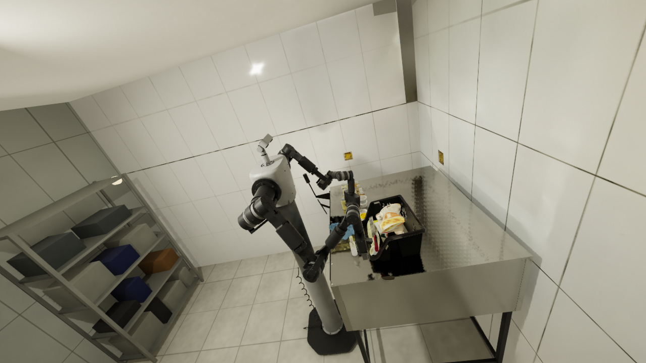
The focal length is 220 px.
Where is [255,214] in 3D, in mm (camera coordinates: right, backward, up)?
(-323, -1073, -160)

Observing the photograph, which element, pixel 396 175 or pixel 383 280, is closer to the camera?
pixel 383 280

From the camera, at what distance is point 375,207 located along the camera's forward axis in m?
1.410

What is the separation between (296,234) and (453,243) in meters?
0.856

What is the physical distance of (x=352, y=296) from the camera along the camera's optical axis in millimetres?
1211

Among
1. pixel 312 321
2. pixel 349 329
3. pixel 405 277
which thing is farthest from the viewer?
pixel 312 321

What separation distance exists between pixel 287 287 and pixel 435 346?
1.669 metres

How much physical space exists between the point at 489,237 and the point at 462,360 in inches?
49.44

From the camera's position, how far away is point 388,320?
1.305m

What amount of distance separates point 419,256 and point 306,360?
1.624 metres

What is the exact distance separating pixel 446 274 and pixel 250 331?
2231mm

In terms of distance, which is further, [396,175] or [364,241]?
[396,175]

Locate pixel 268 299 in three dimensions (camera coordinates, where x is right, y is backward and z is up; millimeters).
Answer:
(-657, -2706, -1433)

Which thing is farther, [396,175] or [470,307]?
[396,175]

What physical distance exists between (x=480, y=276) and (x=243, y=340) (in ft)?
7.752

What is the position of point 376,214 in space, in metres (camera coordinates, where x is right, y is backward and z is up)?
(0.339, -1.428, -0.213)

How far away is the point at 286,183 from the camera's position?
1.400 m

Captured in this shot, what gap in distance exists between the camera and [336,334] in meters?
2.113

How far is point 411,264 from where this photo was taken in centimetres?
117.3

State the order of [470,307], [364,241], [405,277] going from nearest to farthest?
[364,241] → [405,277] → [470,307]

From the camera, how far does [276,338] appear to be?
2.268 m

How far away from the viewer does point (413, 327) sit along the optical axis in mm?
2039

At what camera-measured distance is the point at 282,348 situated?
7.131 ft
